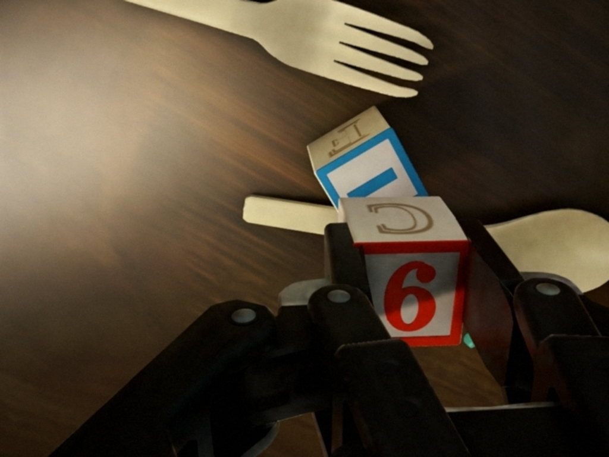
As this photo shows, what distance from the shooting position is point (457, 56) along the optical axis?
0.758 ft

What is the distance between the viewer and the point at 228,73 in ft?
0.75

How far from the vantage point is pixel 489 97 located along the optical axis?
0.24 meters

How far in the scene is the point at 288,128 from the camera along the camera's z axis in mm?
238

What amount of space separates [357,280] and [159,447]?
2.42 inches

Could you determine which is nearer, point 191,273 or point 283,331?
point 283,331

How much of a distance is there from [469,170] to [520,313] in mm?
132

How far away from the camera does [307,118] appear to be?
0.24 m

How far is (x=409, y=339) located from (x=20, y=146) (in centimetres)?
15.7

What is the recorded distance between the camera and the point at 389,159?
21.3cm

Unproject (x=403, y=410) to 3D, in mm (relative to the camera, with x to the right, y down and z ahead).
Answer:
(13, 25, 89)

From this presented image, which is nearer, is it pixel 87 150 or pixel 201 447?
pixel 201 447

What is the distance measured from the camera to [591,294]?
274mm

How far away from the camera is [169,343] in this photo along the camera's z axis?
27.2 centimetres

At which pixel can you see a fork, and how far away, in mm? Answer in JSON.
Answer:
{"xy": [292, 34], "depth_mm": 221}

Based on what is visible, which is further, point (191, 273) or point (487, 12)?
point (191, 273)

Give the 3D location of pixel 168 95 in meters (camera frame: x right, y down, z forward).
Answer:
(-0.048, -0.047, 0.231)

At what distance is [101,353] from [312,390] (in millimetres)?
171
